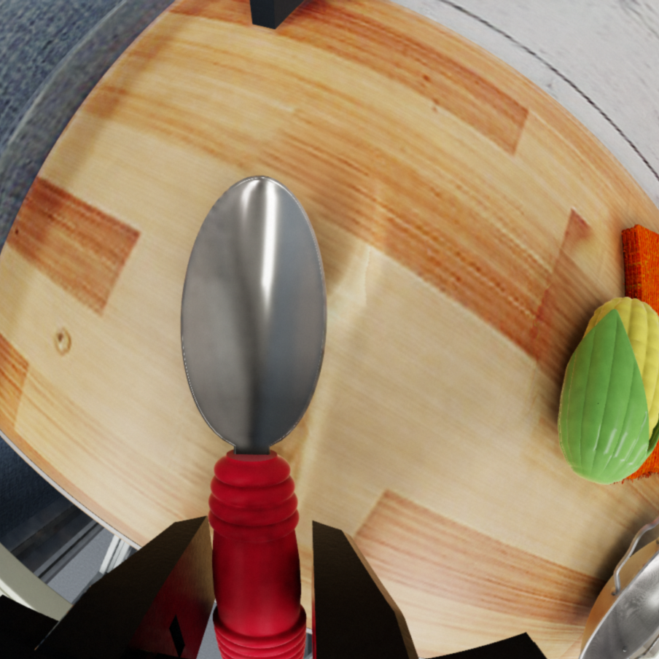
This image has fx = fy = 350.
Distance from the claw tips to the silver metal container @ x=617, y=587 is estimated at 155 mm.
